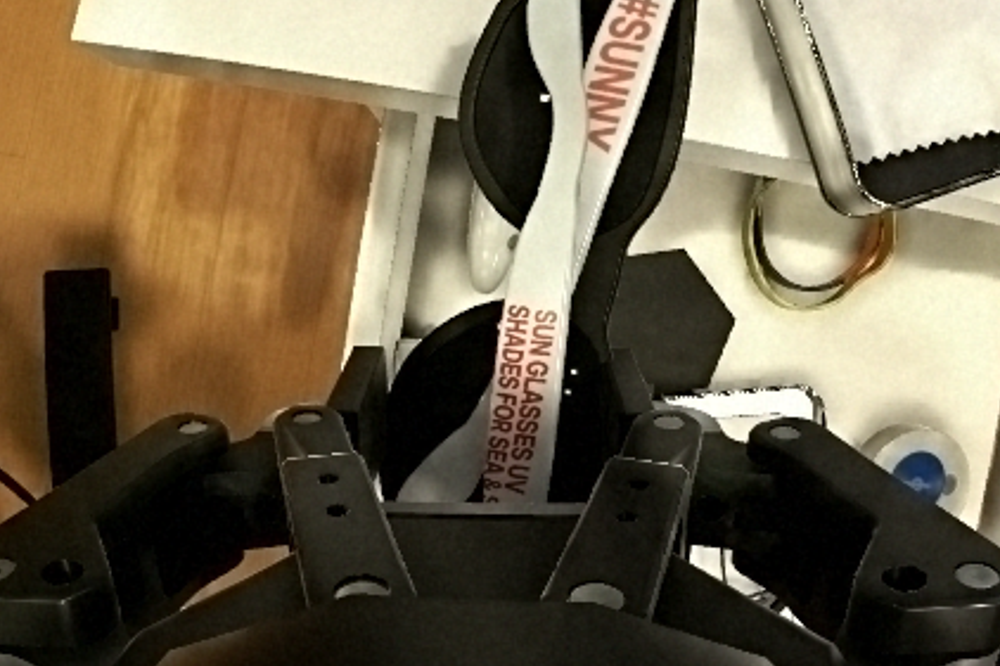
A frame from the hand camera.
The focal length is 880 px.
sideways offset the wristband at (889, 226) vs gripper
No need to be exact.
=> Right: 17 centimeters.
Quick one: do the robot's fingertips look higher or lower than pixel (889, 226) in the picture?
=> Lower.
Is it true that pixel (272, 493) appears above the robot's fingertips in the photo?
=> No.
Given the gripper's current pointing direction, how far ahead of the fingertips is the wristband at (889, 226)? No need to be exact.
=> 17 centimeters.
